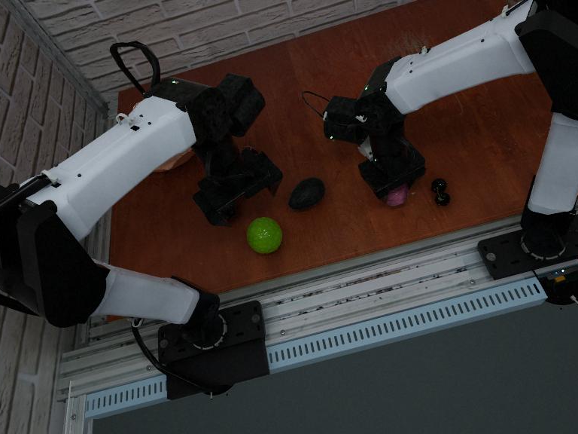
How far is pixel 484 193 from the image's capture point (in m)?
0.78

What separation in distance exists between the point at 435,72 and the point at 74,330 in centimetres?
84.3

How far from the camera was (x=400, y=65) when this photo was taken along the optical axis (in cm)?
51.8

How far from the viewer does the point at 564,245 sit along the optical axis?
1.955 feet

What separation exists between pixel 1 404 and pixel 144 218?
1.400ft

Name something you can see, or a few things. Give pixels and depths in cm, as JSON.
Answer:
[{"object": "dark avocado", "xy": [314, 189], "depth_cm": 80.9}, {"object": "green round fruit", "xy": [266, 238], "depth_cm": 76.8}, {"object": "dark berries", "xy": [439, 184], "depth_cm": 78.0}]

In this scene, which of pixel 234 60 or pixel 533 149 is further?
pixel 234 60

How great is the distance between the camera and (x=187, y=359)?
2.381 feet

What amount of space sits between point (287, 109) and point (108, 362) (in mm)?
689

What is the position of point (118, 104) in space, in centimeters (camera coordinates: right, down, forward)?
(-49.0, -32.3, 117.2)

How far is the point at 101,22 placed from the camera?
1.03 metres

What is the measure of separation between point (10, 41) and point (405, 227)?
3.136ft

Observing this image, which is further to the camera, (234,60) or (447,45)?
(234,60)

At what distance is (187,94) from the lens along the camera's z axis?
46.8 cm

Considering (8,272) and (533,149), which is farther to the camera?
(533,149)

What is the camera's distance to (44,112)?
967 millimetres

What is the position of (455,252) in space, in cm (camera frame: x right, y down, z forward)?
(31.1, 6.7, 73.6)

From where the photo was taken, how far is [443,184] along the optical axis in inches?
30.62
